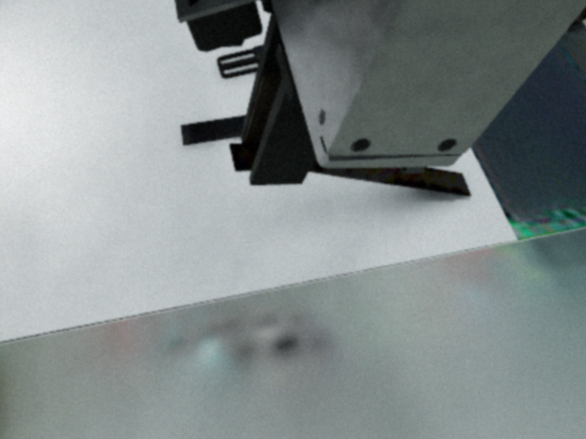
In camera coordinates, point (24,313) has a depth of 284 mm.
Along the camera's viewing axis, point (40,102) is 360 mm out.
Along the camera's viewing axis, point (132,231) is 311 mm out.
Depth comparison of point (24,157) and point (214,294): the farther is point (24,157).
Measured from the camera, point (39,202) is 320 mm away.
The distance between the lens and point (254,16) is 180 mm.
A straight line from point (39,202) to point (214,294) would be 124 mm long.
